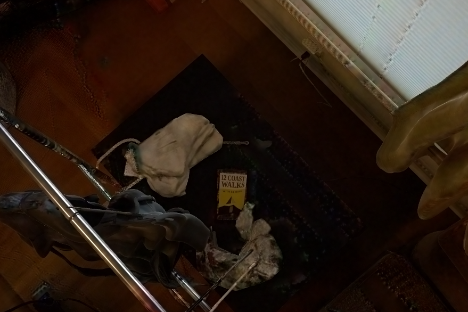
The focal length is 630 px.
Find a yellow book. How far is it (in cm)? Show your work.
Location: (230, 188)
Opposite edges: (231, 219), (232, 169)
Span in pixels = √((232 − 231)² + (219 − 169)²) = 50 px
Real span ≈ 18.3 cm
Depth = focal length × real span ÷ span in pixels = 630 × 18.3 ÷ 50 = 230.6 cm
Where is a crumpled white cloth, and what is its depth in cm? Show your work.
Location: (188, 144)
Opposite edges: (147, 181), (198, 115)
Span in pixels = √((198 − 147)² + (181 − 115)²) = 83 px
Real span ≈ 30.6 cm
Depth = focal length × real span ÷ span in pixels = 630 × 30.6 ÷ 83 = 232.3 cm
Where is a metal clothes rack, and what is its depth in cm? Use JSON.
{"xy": [93, 241], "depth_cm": 110.1}
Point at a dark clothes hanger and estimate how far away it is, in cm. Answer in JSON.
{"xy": [219, 280], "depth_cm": 125.6}
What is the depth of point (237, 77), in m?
2.882
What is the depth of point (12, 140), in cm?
113.2
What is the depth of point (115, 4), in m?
2.932
